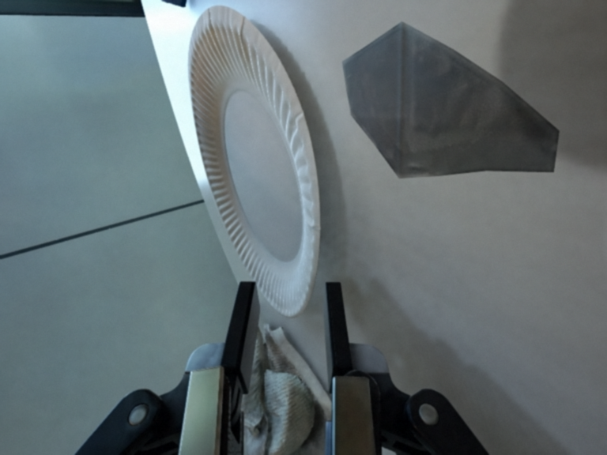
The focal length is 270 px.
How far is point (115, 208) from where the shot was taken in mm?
734

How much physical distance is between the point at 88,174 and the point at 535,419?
0.986 m

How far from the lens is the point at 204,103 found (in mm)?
239

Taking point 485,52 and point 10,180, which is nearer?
point 485,52

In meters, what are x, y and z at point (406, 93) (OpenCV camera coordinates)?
(0.033, -0.043, 0.085)

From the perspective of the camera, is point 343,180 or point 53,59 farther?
point 53,59

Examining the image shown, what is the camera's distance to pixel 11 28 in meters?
0.942

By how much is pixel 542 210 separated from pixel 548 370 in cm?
4.8

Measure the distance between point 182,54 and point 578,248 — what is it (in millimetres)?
360

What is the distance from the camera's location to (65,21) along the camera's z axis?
3.380ft

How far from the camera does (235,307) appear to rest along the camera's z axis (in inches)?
4.08

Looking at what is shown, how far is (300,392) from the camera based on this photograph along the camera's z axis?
0.864ft

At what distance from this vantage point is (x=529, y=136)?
2.46 inches

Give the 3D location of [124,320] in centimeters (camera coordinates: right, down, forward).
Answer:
(-41.4, 21.5, 61.5)

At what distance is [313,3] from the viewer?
10.6 cm

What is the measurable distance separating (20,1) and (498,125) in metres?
1.703

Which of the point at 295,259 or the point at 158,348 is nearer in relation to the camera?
the point at 295,259
